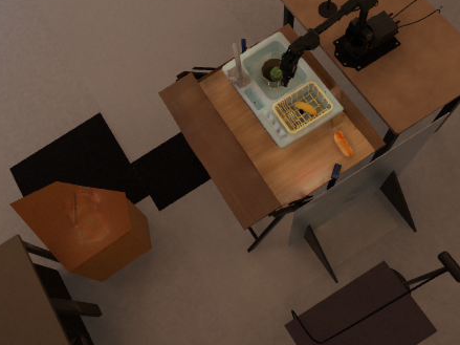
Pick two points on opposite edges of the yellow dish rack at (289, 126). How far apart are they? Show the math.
Real span ≈ 18.8 cm
Opposite edges: (280, 121), (324, 93)
Apparent span = √((324 - 280)² + (121 - 93)²) = 52 px
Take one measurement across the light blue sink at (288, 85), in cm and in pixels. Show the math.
Real span ≈ 27.0 cm
Opposite edges: (252, 112), (311, 68)
Apparent span = √((311 - 252)² + (112 - 68)²) = 74 px
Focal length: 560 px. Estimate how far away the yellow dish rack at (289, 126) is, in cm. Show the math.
Depth = focal length × real span / apparent span = 560 × 18.8 / 52 = 202.5 cm
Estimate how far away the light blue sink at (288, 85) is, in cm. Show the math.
Depth = focal length × real span / apparent span = 560 × 27.0 / 74 = 204.3 cm
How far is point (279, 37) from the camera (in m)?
2.116
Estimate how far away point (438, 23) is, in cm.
217.9
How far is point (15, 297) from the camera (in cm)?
208.1
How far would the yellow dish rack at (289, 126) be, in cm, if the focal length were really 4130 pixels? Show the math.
Depth = focal length × real span / apparent span = 4130 × 18.8 / 52 = 1493.2 cm
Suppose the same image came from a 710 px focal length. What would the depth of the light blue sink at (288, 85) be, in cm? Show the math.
Depth = focal length × real span / apparent span = 710 × 27.0 / 74 = 259.1 cm
